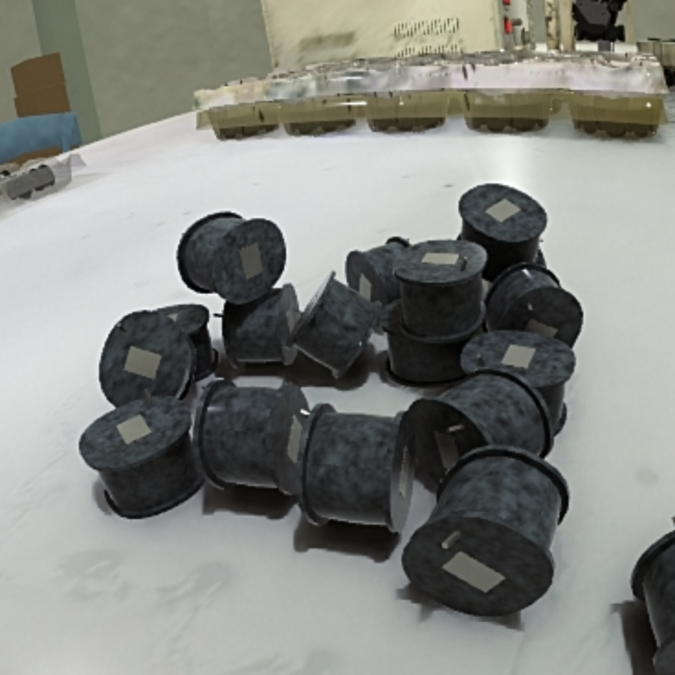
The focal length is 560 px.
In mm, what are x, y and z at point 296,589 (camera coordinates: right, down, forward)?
(-9, 60, 123)

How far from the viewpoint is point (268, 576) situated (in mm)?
127

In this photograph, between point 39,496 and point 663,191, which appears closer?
point 39,496

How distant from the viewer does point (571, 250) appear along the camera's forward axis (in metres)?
0.266

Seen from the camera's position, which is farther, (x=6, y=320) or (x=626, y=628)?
(x=6, y=320)

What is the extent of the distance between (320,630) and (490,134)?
1.752ft

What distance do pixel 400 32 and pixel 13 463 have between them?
1.083 m

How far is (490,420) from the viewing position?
0.408ft

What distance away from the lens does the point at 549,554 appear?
9.1 centimetres

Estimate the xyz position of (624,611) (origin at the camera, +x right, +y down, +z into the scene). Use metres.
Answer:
(0.063, 0.061, 0.102)

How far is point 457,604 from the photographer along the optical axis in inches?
4.33

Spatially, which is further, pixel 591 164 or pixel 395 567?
pixel 591 164

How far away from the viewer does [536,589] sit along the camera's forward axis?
0.316 feet

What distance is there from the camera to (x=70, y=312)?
27.9 centimetres

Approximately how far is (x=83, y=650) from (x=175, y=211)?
1.209ft

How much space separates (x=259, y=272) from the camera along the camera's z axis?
0.191 meters

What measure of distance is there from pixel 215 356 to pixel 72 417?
61mm
